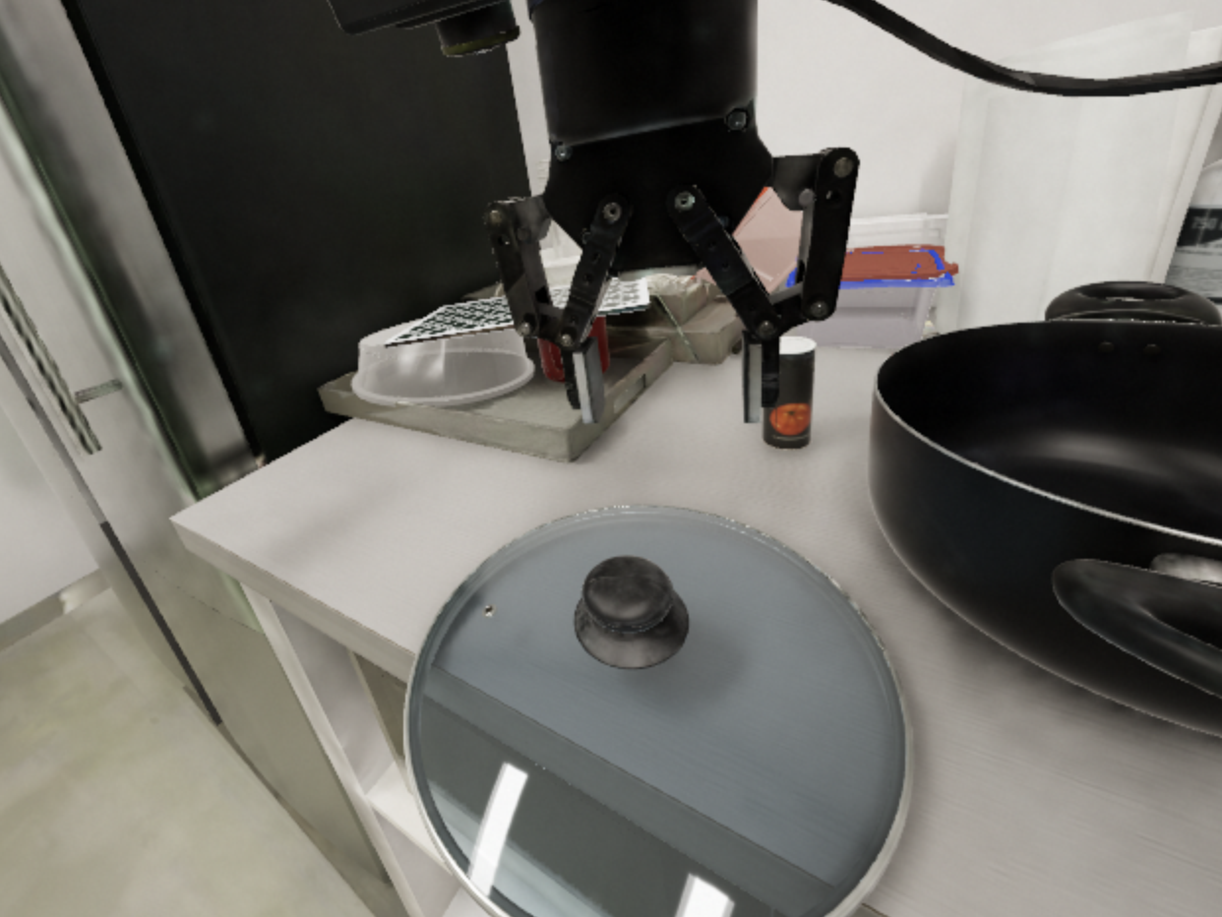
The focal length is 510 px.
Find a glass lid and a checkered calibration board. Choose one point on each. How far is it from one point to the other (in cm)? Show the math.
Glass lid: pixel (734, 744), depth ≈ 20.9 cm
Checkered calibration board: pixel (453, 323), depth ≈ 61.3 cm
Gap in the image plane ≈ 29.5 cm
Depth gap = 61.3 - 20.9 = 40.4 cm
Distance = √(gap in the image plane² + depth gap²) = √(29.5² + 40.4²) = 50.0 cm
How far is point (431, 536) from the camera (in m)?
0.410
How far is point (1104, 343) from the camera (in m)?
0.337
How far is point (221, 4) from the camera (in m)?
0.557
